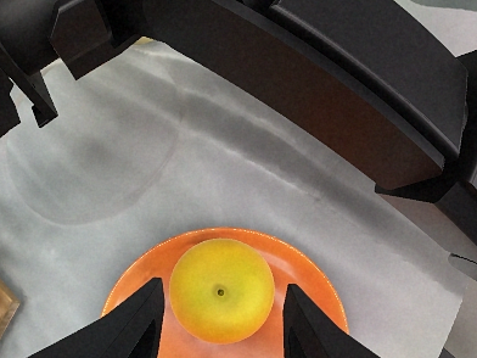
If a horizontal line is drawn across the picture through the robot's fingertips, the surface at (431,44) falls above it.
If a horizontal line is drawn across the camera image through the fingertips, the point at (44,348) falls below it.
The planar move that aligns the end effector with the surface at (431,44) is 97mm right and 91mm up.
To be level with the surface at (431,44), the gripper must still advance 63mm.
